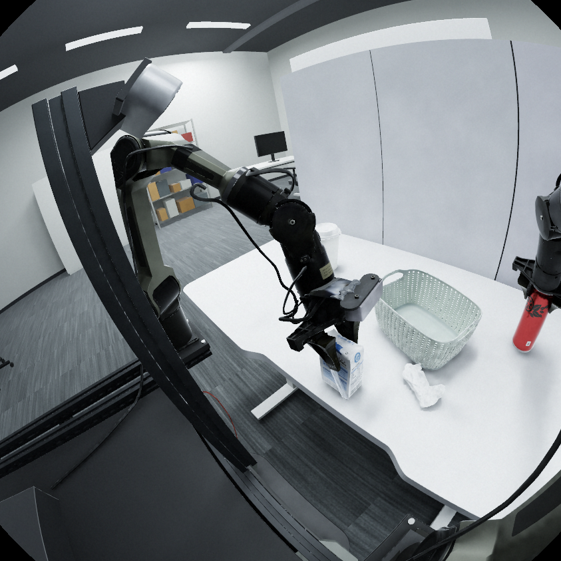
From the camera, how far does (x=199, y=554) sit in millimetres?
199

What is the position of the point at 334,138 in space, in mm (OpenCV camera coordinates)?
(184, -488, 778)

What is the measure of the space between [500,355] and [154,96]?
63.0 cm

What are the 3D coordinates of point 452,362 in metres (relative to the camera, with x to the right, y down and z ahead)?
(0.332, 0.158, 0.403)

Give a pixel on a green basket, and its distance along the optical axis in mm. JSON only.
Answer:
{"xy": [438, 343], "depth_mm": 347}

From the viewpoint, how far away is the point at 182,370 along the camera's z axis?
0.200 m

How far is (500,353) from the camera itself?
37.9 centimetres

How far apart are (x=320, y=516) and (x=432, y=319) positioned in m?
0.702

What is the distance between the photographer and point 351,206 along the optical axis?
87.9 centimetres

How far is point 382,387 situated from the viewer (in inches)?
15.87

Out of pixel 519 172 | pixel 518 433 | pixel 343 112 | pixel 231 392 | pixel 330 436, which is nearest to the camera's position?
pixel 518 433

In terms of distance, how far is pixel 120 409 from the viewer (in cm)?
44.0

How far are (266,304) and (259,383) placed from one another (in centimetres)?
82.5

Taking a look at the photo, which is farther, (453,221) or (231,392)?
(231,392)

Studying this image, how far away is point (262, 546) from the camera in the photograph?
213 mm

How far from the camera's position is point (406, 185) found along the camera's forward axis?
0.669m

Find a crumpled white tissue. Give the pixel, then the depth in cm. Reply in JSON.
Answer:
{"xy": [416, 384], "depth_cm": 37.4}

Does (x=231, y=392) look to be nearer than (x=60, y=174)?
No

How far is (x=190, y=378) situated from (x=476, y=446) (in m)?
0.419
